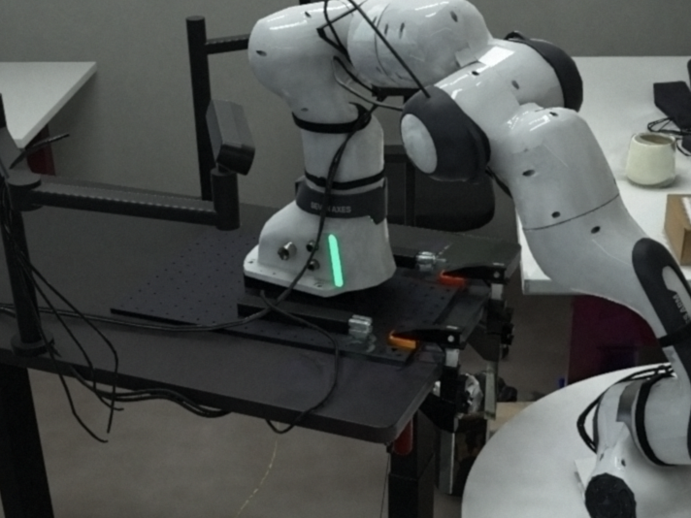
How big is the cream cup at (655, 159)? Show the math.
Physical span ≈ 10.3 cm
Opposite edges: (628, 158), (675, 160)
Span in the image = √((675 - 628)² + (160 - 158)²) = 47 px
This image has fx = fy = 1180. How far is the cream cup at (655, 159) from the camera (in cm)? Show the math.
Distance = focal length · physical span / span in the image = 1180 · 10.3 / 47 = 258.6 cm
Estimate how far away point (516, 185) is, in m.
1.248
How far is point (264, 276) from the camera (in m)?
1.707
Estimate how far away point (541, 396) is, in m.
3.329
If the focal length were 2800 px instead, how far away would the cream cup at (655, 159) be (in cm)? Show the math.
Distance = focal length · physical span / span in the image = 2800 · 10.3 / 47 = 613.6 cm
